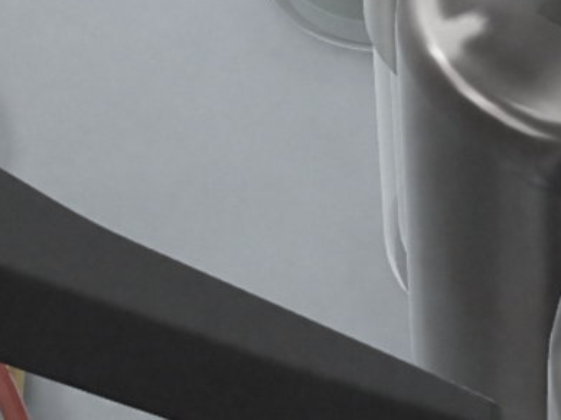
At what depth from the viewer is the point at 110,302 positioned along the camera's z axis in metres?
0.160

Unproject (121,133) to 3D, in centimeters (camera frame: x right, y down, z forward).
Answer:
(-2.7, -1.3, 40.3)

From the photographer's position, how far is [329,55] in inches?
16.26

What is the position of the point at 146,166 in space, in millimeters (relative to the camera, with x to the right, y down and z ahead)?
(-23, -7, 396)

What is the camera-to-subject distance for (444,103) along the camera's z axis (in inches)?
9.63

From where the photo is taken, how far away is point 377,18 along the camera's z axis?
32.8cm

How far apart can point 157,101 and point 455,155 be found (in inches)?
6.52

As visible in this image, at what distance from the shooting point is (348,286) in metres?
0.373

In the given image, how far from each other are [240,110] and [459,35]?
0.525ft

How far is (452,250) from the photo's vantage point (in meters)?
0.259

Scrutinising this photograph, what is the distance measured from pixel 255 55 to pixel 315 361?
0.253 metres

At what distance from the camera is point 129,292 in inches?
6.36

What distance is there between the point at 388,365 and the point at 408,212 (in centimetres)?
10.3

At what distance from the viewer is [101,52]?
0.418 meters

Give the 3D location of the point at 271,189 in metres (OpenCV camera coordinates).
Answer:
(-0.001, -0.003, 0.390)

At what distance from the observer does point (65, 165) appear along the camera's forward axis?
1.305 ft
